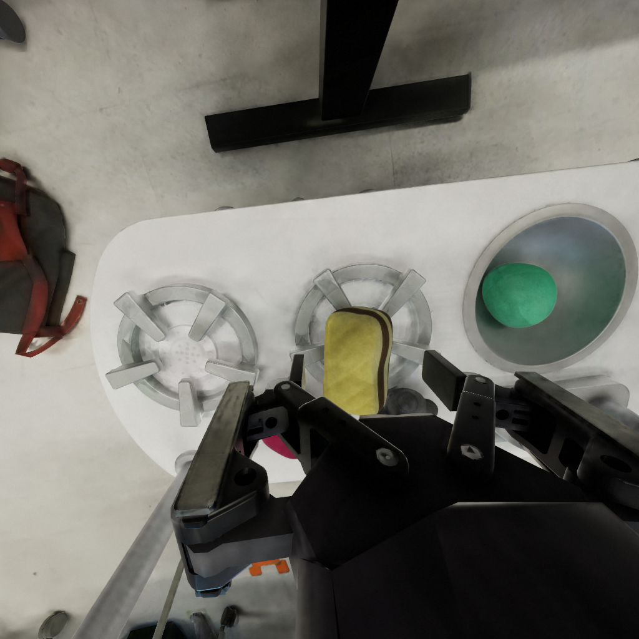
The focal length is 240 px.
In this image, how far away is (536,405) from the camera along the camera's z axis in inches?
4.25

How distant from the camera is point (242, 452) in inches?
3.59

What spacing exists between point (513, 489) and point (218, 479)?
81mm

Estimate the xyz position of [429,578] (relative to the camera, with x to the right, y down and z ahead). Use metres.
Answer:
(0.015, 0.035, 0.032)

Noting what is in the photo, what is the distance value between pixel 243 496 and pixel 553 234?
346 millimetres

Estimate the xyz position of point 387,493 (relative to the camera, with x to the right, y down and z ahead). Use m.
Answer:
(0.019, 0.048, 0.066)

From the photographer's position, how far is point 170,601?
28.34 inches

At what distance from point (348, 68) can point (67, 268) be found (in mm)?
810

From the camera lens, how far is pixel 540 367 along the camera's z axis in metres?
0.249

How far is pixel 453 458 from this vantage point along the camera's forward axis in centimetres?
7.1

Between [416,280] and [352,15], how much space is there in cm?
37.9

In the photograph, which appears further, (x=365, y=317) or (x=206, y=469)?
(x=365, y=317)

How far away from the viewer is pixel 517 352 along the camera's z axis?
26.9 centimetres

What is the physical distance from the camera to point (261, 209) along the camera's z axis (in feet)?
0.689

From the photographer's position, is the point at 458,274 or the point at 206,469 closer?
the point at 206,469

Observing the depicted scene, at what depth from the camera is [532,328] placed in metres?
0.284

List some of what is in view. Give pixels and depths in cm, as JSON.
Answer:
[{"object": "grey backpack", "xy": [33, 279], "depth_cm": 58.4}]

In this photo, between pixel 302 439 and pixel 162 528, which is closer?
pixel 302 439
